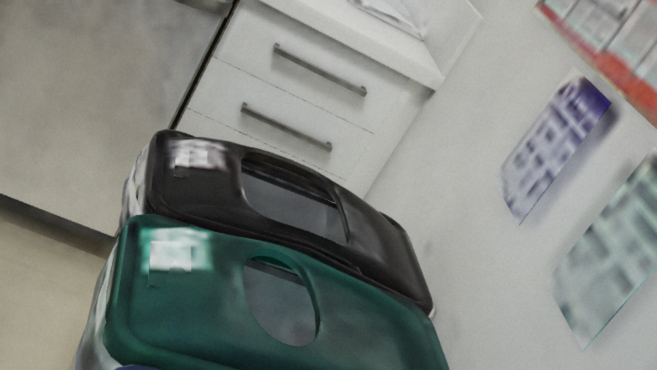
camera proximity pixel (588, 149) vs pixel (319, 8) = pixel (588, 149)
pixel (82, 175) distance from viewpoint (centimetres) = 186
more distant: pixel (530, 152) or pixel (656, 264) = pixel (530, 152)
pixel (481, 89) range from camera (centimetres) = 159
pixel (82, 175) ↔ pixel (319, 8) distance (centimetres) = 69
